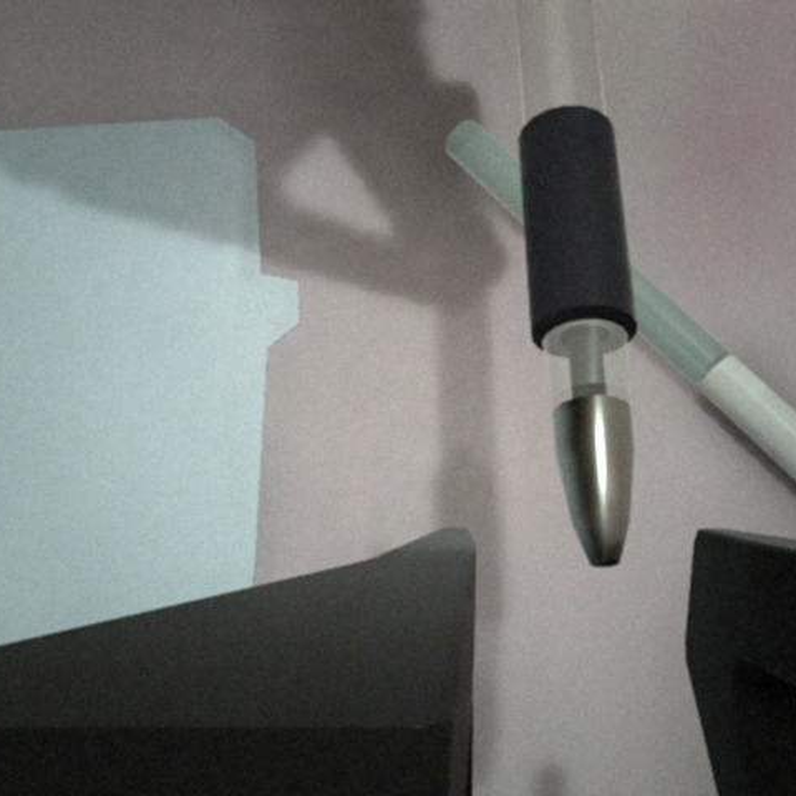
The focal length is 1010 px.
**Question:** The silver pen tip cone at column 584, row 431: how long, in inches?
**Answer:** 0.7 inches

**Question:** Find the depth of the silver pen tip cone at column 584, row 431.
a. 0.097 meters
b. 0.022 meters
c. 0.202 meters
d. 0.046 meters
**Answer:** a.

